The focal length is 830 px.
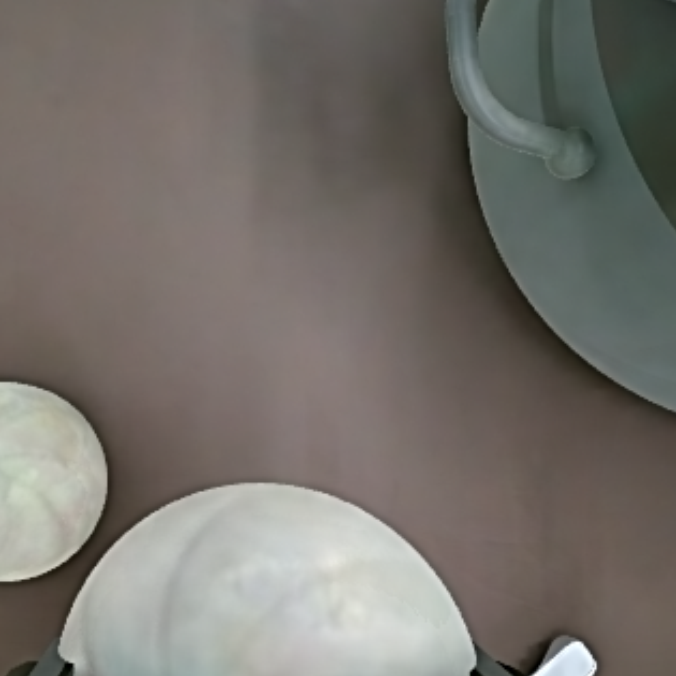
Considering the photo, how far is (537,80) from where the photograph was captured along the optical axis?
10.72 inches

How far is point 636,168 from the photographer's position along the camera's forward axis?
0.768 feet

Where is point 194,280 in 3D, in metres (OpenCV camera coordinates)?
(-0.062, -0.024, 0.348)

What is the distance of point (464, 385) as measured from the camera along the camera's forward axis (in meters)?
0.36

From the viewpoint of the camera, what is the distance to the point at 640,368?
30.8 centimetres

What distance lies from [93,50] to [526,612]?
0.985 ft

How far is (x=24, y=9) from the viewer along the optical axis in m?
0.35

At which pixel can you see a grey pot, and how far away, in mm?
(539, 48), 270 mm

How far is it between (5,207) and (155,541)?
247 millimetres

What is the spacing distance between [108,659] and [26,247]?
248mm

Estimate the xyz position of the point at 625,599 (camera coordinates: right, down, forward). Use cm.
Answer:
(11.8, 11.0, 36.0)

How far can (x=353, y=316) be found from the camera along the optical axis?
356mm

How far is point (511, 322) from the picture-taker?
36.4 cm

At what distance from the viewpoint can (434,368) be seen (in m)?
0.36

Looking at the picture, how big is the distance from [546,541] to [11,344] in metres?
0.24
